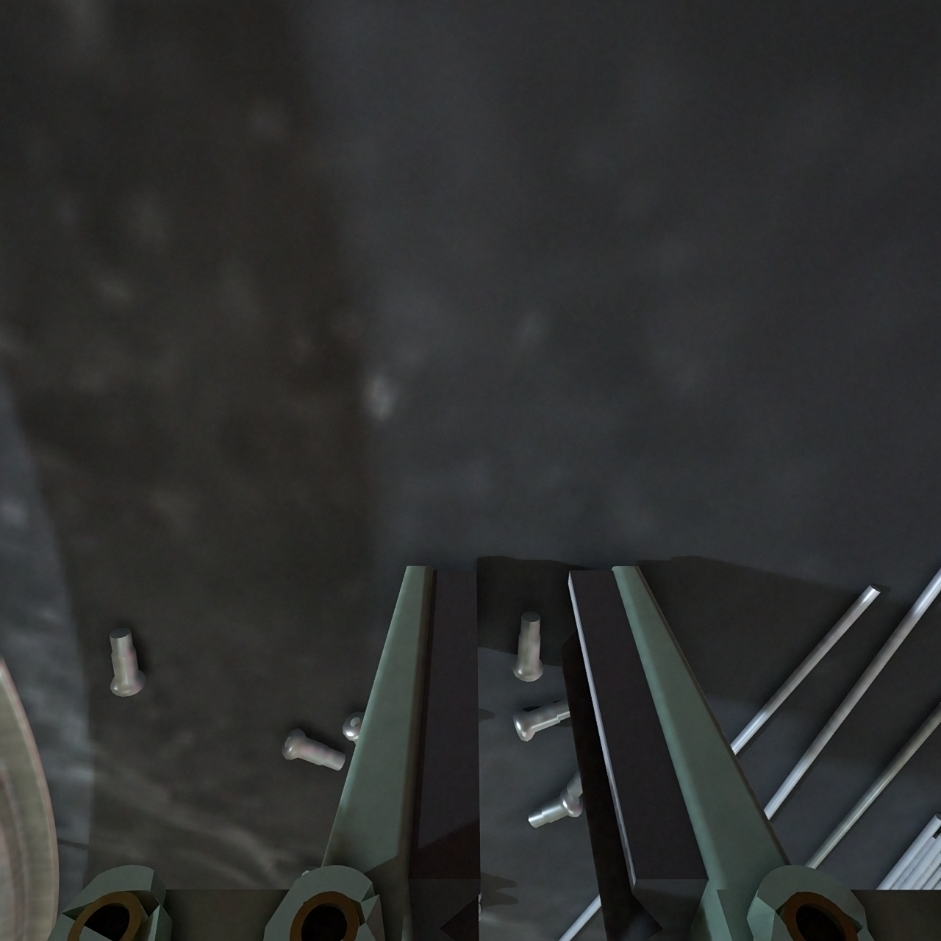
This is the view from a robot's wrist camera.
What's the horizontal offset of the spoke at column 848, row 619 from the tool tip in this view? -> It's 64 mm right.
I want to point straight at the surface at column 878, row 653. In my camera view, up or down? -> It's down.
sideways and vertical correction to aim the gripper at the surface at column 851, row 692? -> The offset is 71 mm right and 26 mm down.
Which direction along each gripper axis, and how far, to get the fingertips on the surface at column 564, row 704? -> It needs 11 mm right, 28 mm down and 5 mm forward.
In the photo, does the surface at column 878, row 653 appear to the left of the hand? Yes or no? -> No.
